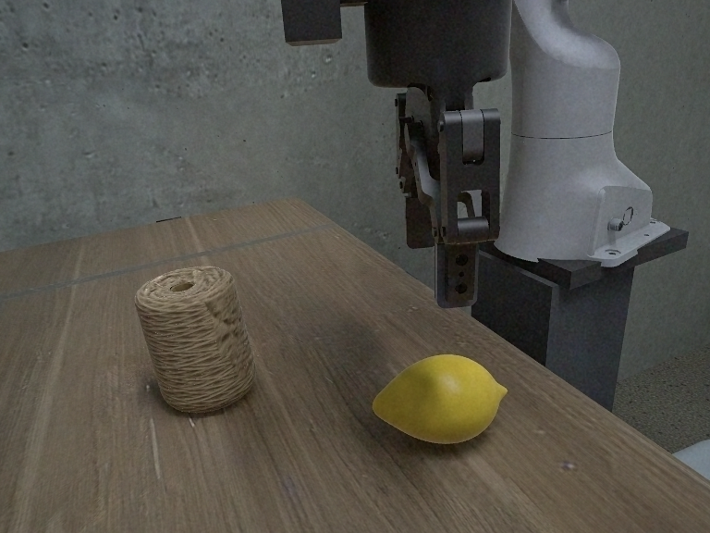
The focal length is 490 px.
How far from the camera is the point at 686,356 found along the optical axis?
1812 millimetres

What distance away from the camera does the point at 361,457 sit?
341 millimetres

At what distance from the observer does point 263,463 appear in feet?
1.127

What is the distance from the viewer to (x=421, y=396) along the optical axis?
321mm

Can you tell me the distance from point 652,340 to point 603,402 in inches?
48.91

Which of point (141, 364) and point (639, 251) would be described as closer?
point (141, 364)

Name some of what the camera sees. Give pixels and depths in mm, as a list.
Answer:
- yellow lemon [418, 410]: 320 mm

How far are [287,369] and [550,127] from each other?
1.228 feet

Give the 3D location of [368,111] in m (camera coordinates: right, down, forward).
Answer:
(0.027, -0.316, 1.009)

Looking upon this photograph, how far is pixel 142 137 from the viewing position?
856mm

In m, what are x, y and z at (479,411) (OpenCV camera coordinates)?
(0.080, 0.093, 0.319)

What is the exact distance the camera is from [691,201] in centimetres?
154.5

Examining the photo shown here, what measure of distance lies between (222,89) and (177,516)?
754 millimetres

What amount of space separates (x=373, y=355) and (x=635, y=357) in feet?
5.226

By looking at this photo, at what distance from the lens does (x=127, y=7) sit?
2.577 feet

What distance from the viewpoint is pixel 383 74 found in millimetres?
248

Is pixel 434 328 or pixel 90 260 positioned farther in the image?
pixel 90 260

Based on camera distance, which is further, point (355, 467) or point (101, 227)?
point (101, 227)
